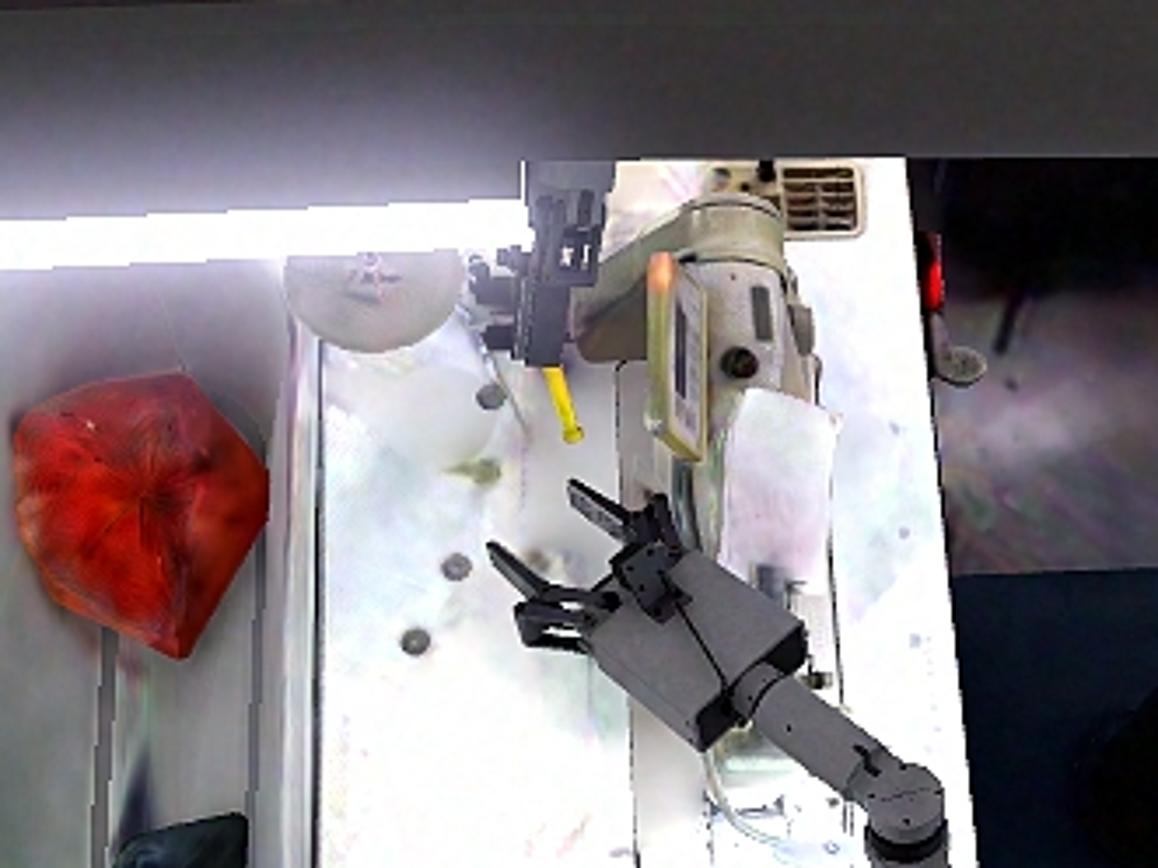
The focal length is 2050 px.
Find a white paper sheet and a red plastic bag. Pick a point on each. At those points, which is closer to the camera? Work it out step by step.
White paper sheet: at (760, 474), depth ≈ 156.3 cm
Red plastic bag: at (159, 554), depth ≈ 189.6 cm
Comparison: 156.3 < 189.6
Closer: white paper sheet
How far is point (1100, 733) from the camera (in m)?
2.27
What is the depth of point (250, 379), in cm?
200.8
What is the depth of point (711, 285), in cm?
163.5
